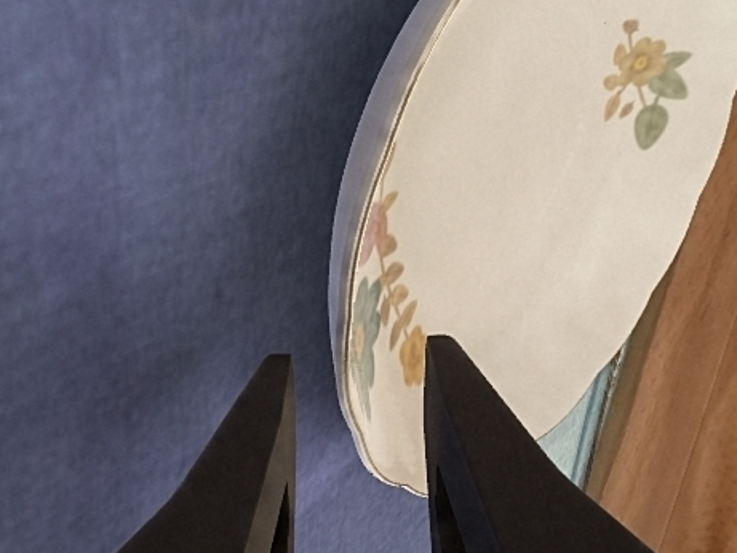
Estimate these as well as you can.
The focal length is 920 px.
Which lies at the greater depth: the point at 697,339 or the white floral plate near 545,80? point at 697,339
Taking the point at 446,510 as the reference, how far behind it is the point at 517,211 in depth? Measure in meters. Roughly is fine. 0.07
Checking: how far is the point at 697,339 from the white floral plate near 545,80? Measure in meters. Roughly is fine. 0.16
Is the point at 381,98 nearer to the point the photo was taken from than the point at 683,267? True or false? True.
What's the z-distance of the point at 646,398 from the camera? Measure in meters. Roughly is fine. 0.28
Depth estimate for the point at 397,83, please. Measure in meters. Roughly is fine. 0.10
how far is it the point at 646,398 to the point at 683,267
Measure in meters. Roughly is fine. 0.05
